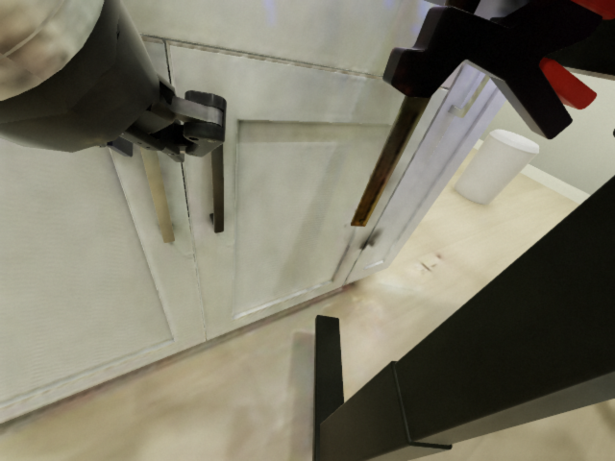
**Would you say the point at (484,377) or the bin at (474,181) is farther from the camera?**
the bin at (474,181)

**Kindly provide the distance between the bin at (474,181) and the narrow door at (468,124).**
55.4 inches

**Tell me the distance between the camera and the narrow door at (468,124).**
20.7 inches

